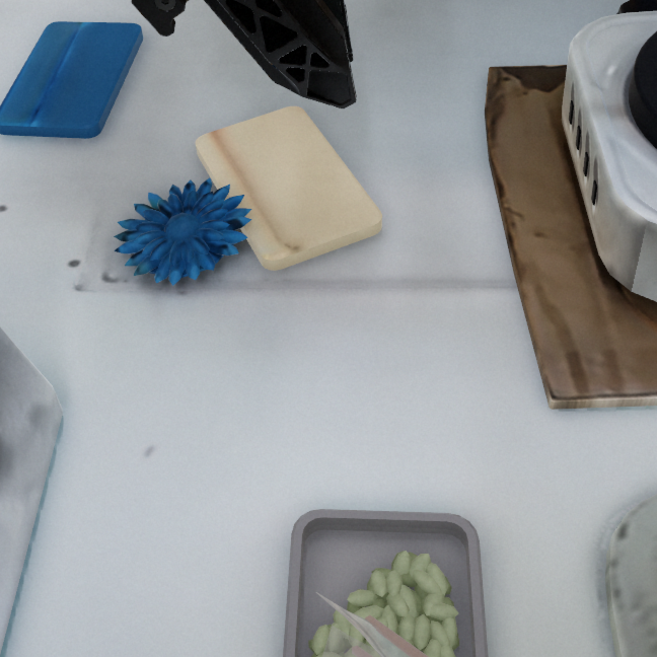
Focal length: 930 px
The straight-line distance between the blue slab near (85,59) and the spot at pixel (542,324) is 27.5 centimetres.
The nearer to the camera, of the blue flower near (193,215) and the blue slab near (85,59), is the blue flower.
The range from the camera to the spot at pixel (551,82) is 44.6 centimetres.
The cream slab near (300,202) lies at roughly 39.6 centimetres from the camera.
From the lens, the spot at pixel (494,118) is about 43.1 centimetres away.
